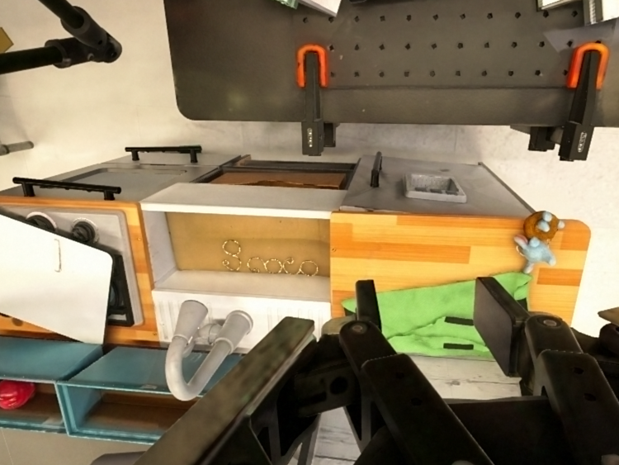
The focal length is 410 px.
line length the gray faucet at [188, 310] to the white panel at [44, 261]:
317 mm
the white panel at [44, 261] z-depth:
731 mm
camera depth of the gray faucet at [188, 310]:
583 mm
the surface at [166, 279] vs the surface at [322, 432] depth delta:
261 mm
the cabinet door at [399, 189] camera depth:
775 mm
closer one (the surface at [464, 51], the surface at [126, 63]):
the surface at [464, 51]
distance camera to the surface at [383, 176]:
876 mm
